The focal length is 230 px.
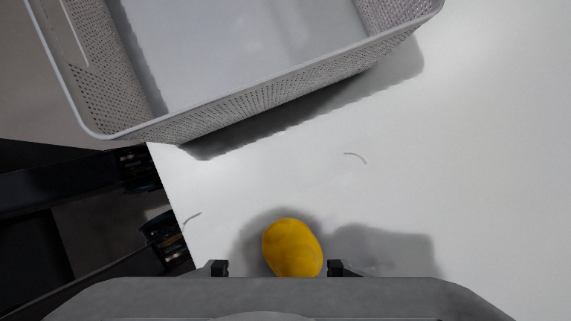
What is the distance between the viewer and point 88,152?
2.973 feet

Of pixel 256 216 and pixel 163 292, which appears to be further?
pixel 256 216

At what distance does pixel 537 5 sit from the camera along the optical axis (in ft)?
1.149

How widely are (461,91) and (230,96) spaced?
1.101ft

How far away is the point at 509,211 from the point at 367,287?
0.350m

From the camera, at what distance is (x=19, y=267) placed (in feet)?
1.925

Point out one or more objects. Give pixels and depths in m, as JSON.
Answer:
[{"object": "yellow duck toy", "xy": [290, 235], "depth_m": 0.280}]

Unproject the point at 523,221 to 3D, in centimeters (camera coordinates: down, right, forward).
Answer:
(8.8, 34.1, 33.3)

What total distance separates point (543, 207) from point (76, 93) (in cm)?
58.0

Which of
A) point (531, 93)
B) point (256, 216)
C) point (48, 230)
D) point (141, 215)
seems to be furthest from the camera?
point (141, 215)

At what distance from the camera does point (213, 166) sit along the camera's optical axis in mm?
317

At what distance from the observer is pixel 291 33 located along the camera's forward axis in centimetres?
32.7

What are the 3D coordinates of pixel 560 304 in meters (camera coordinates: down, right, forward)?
(0.204, 0.389, 0.330)

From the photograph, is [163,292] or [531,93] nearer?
[163,292]

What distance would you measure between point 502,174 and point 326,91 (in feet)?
0.920

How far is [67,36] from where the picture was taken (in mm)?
1062

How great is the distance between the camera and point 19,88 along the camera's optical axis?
1.042 m

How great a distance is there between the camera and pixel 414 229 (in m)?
0.326
